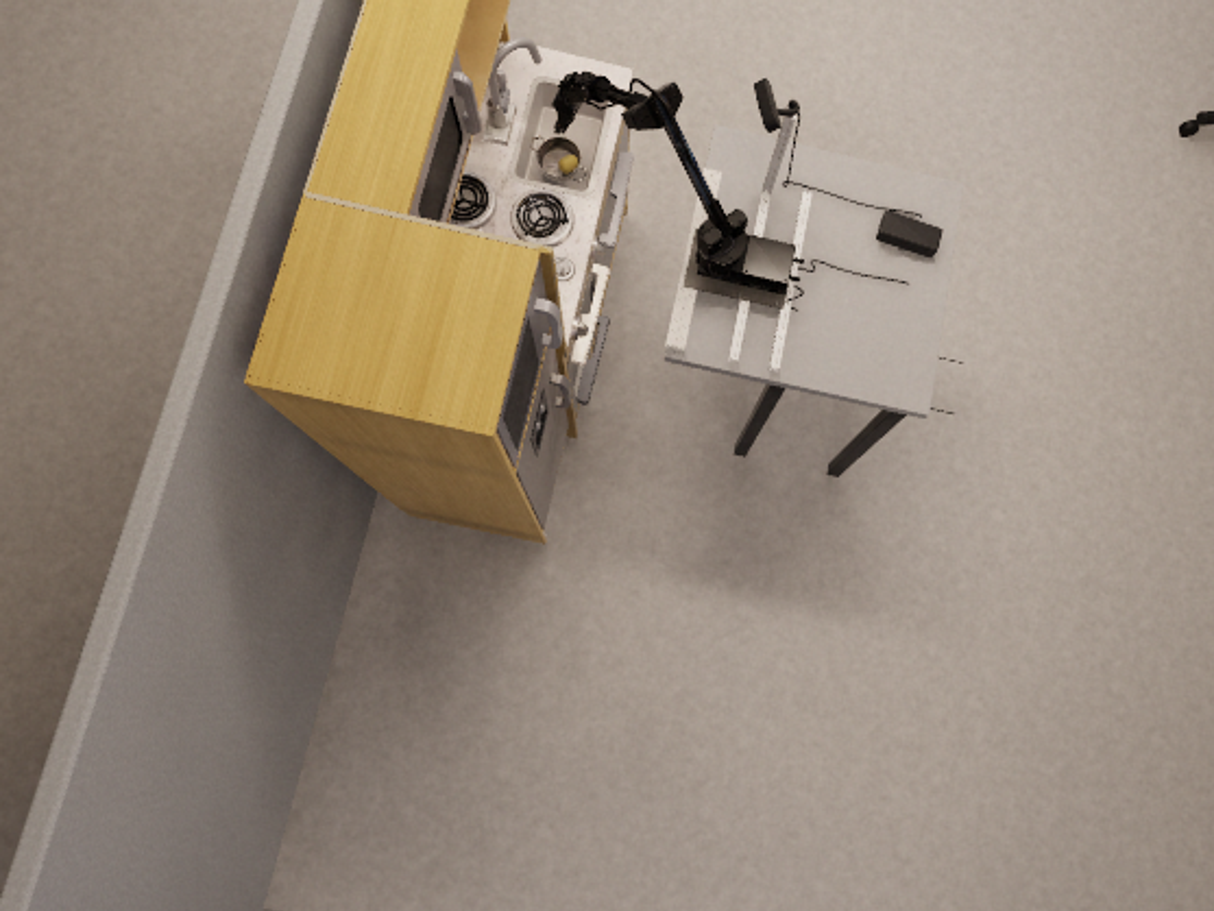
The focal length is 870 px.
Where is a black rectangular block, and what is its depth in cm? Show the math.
Position in the image: (916, 238)
Endpoints: (879, 224), (939, 244)
Apparent size = sqrt((939 - 879)**2 + (244 - 224)**2) = 63 px
Real size ~ 13.2 cm
Depth = focal length * real size / apparent size = 870 * 13.2 / 63 = 182.3 cm
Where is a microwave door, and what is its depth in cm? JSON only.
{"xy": [445, 166], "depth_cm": 153.4}
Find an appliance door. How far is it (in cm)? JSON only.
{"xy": [515, 413], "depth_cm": 145.9}
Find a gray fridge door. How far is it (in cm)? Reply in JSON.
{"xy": [530, 471], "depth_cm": 178.2}
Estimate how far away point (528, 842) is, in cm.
220.7
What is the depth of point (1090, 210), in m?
2.69
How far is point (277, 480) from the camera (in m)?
1.67
